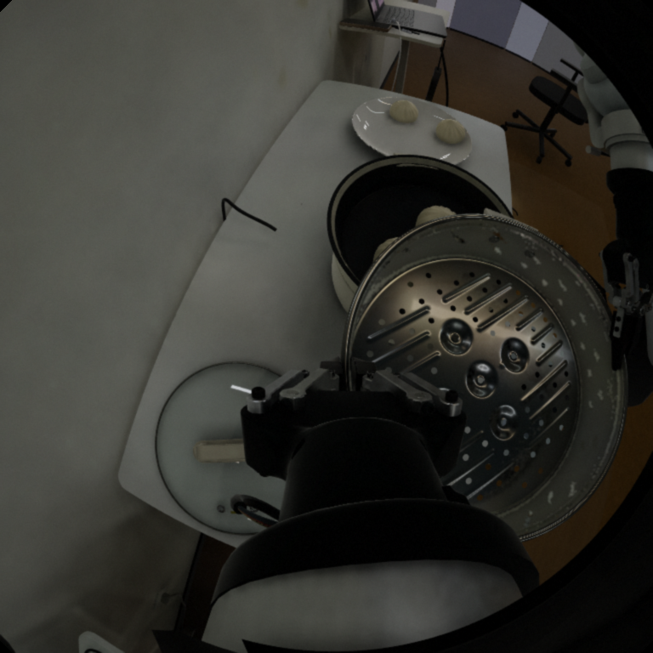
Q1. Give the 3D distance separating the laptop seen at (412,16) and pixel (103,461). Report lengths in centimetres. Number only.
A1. 162

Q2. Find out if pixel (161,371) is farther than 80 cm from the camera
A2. no

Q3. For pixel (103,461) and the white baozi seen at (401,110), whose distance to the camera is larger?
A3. white baozi seen at (401,110)

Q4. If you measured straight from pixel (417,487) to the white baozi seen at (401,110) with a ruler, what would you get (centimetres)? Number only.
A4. 86

